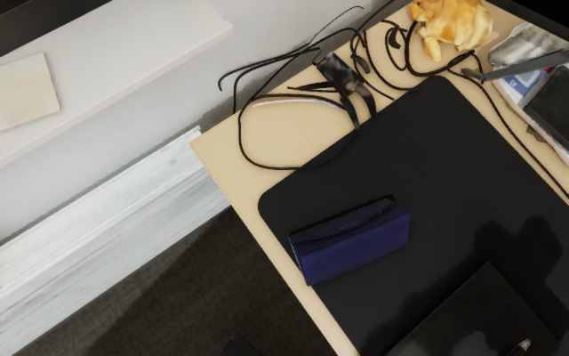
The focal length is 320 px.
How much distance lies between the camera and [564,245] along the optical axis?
0.495 meters

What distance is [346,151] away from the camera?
1.707 ft

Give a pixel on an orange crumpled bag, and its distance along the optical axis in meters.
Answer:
(459,26), 0.538 meters

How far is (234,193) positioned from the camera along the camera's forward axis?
1.629ft

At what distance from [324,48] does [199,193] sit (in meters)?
0.512

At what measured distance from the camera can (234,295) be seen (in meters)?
1.160

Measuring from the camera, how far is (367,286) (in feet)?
1.525

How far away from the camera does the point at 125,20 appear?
1.799ft

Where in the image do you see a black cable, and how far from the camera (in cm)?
[412,27], 59.0 cm

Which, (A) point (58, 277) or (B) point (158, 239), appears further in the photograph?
(B) point (158, 239)

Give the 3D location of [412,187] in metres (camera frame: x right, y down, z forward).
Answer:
(0.201, 0.015, 0.509)

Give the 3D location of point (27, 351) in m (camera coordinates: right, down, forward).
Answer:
(-0.857, 0.576, 1.081)

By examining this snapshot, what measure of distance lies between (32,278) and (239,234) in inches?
27.23

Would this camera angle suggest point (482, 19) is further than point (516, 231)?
Yes

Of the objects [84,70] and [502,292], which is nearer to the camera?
[502,292]

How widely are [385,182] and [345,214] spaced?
84mm

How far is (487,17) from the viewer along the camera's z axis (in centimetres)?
52.7

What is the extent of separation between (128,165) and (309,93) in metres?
0.456

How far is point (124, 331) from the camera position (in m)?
1.111
